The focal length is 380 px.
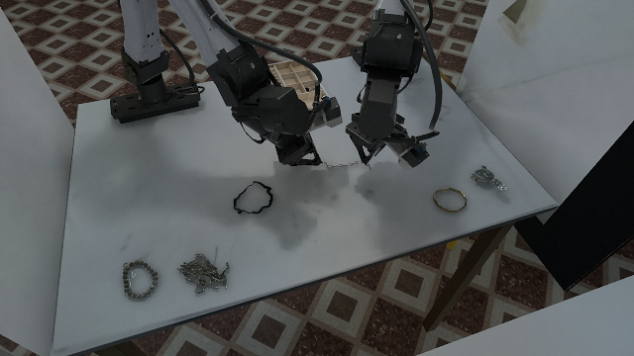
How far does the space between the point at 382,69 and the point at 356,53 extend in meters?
0.46

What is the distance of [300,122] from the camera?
615mm

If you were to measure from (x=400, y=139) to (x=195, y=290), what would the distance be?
42.2cm

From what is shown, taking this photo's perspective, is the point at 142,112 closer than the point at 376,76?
No

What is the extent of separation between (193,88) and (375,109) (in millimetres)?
530

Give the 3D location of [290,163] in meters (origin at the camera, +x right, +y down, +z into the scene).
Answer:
(-0.050, -0.028, 0.738)

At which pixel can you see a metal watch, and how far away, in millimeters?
[479,176], 776 millimeters

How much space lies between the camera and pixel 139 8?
0.66 metres

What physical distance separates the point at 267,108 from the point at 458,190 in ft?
1.37

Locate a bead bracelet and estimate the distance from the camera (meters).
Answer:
[128, 267], 0.648 meters

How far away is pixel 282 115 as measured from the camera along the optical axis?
0.59 m

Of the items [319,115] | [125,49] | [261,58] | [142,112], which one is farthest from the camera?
[142,112]

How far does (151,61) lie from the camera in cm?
78.1

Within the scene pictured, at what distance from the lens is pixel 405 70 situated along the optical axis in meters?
0.61

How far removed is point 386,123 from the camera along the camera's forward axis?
1.911ft

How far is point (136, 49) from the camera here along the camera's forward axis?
0.75 m

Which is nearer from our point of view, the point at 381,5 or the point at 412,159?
the point at 381,5

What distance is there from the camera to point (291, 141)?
708 millimetres

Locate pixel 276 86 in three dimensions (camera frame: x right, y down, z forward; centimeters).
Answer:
(-6.7, -15.4, 64.4)
